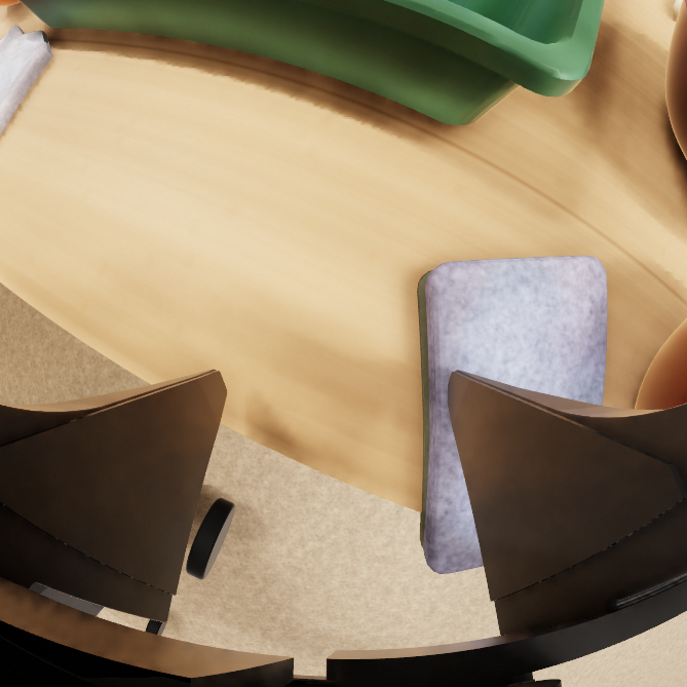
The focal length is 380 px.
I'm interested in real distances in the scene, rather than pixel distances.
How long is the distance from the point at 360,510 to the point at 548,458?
0.595 m

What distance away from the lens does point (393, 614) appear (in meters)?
0.596

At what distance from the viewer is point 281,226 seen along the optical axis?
0.138 metres

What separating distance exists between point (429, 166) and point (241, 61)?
0.331ft

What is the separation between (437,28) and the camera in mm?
81

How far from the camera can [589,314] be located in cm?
12.0

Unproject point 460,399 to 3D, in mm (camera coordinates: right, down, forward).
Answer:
(34, 17, 107)

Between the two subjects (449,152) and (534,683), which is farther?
(449,152)

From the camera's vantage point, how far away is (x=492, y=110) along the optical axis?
0.138 meters

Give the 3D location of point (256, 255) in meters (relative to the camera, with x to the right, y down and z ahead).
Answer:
(-0.033, -0.033, 0.138)

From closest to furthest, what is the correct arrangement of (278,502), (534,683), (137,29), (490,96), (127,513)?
1. (534,683)
2. (127,513)
3. (490,96)
4. (137,29)
5. (278,502)

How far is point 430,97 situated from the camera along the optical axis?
122 millimetres

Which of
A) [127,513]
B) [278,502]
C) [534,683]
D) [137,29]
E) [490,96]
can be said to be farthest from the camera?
[278,502]

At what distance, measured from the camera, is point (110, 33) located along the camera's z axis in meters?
0.137

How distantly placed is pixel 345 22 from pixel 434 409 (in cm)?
14.0

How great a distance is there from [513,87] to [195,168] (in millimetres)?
127

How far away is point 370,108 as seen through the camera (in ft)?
0.453

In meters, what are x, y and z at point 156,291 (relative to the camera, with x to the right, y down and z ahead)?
(-0.074, -0.021, 0.138)

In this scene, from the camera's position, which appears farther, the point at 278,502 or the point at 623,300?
the point at 278,502

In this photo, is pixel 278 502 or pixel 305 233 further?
pixel 278 502

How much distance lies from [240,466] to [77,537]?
58.4 cm

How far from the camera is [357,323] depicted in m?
0.139

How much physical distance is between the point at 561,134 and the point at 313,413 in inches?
6.57
